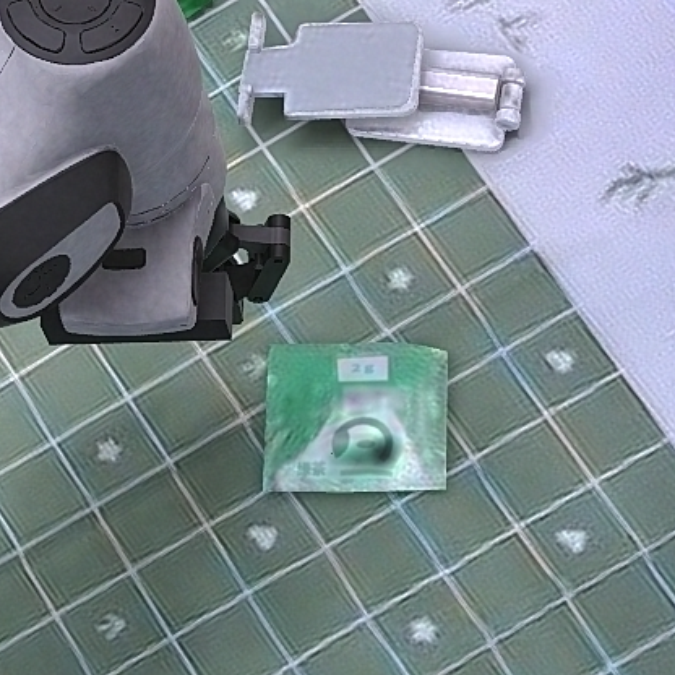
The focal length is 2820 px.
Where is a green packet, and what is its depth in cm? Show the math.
Position in the image: (364, 406)
Opposite edges: (266, 417), (445, 417)
Apparent span = 445 - 266 = 179 px
Actual span ~ 10.1 cm
Depth = focal length * actual span / apparent span = 2820 * 10.1 / 179 = 159.1 cm
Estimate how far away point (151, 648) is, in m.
1.563
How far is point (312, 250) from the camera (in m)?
1.633
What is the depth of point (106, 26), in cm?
120.8
